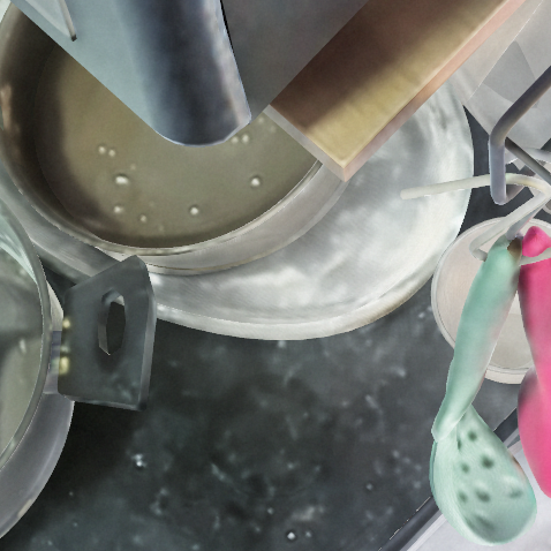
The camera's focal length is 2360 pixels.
Query: Q: distance between the green slotted spoon @ x=461, y=473 and the spot at x=9, y=394, in inches? Digits only.
Result: 10.8
Query: Give me the depth of the green slotted spoon @ x=461, y=473. I need it in inches. Digits only.
Result: 38.3
Query: What distance separates the spot at x=140, y=188 from the spot at x=407, y=143, in inches? Digits only.
Result: 5.4
Query: Please tell me the depth of the spot at x=9, y=394 as seen from the camera. I need it in inches. Digits only.
Result: 45.3
Query: Checking: how far is the spot at x=407, y=143 from my camera right now, in inches? Digits only.
Result: 46.8
Query: Please compare the spot at x=293, y=34 and the spot at x=140, y=188 and say which is nearer to the camera.
Result: spot at x=293, y=34
Query: Looking at this photo, is the spot at x=87, y=277 farther from the camera than the spot at x=142, y=15? Reply YES or NO.
Result: YES
